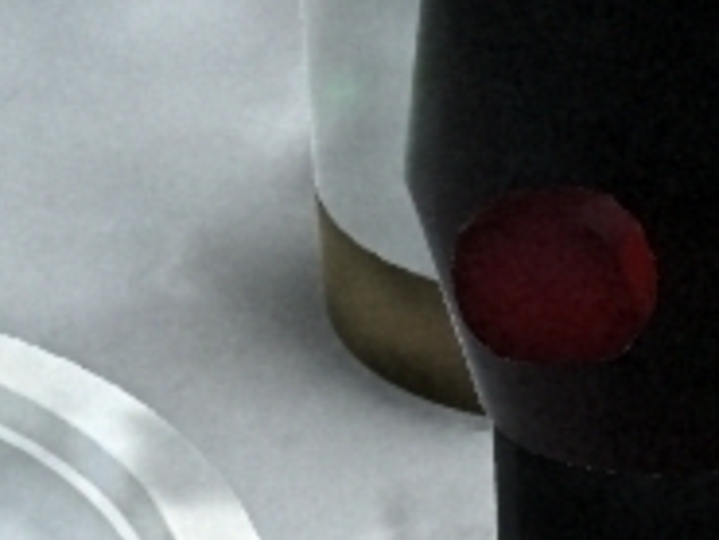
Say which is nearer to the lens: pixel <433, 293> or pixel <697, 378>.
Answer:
pixel <697, 378>
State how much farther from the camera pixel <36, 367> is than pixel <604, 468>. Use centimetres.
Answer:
43.2 centimeters
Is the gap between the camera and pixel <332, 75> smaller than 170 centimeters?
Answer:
yes
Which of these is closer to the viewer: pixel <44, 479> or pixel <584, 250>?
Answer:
pixel <584, 250>
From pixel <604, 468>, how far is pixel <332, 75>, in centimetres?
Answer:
43.9 centimeters
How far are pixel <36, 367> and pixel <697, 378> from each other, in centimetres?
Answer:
44.4 centimeters
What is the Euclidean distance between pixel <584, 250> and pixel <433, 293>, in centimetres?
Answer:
45.7 centimeters
